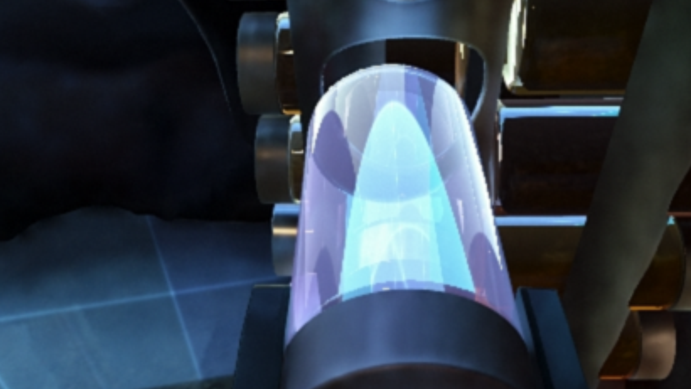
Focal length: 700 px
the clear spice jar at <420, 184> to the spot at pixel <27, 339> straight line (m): 0.360
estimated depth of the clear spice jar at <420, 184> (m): 0.130
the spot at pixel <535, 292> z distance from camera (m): 0.122
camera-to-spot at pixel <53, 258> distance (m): 0.457
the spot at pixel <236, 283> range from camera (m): 0.440
